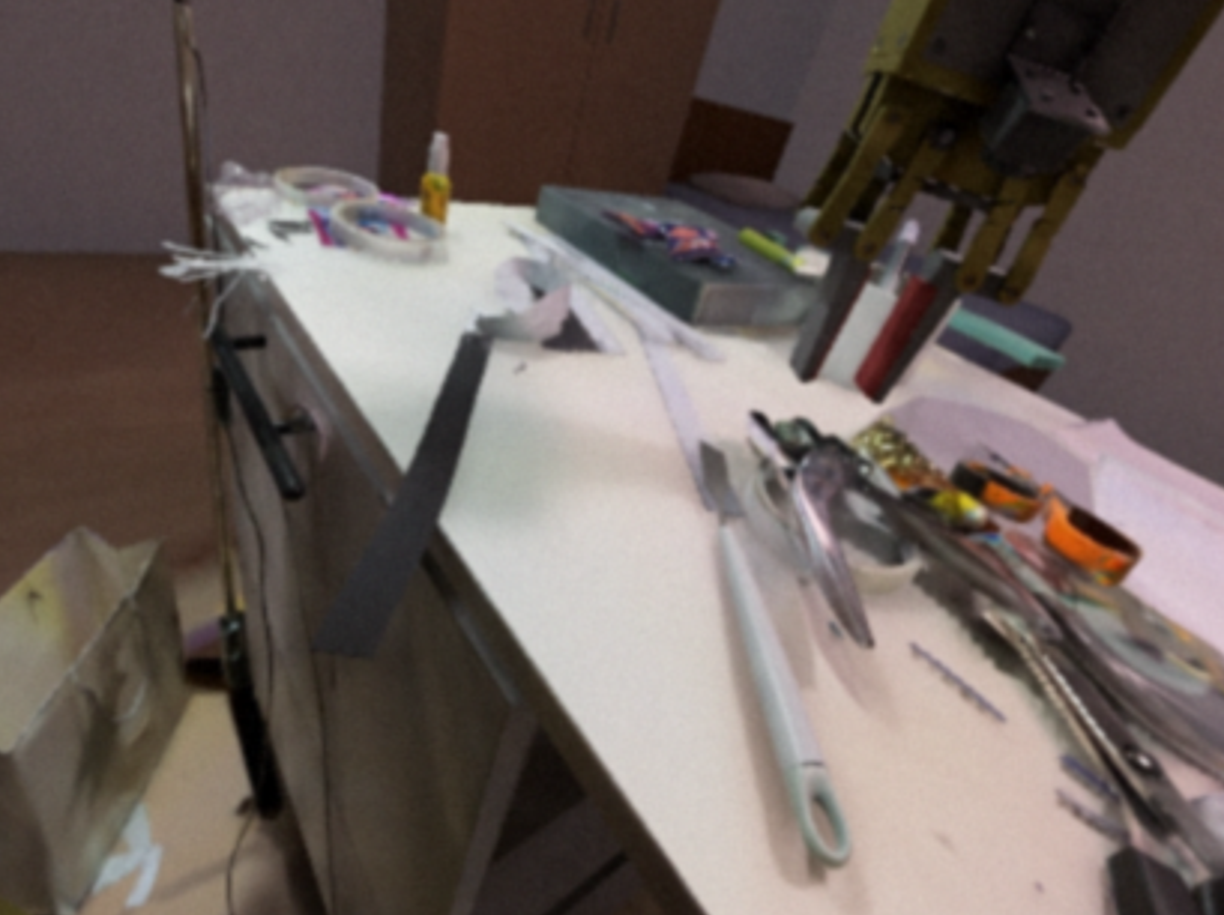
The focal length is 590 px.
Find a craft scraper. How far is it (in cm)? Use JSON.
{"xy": [767, 665], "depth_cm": 20.5}
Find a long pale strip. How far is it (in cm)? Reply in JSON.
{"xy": [689, 423], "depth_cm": 35.6}
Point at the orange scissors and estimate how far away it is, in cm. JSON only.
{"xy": [1063, 533], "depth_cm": 25.6}
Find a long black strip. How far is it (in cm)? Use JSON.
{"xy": [411, 503], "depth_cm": 24.1}
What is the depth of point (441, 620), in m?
0.25
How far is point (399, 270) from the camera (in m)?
0.44
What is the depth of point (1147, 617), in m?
0.28
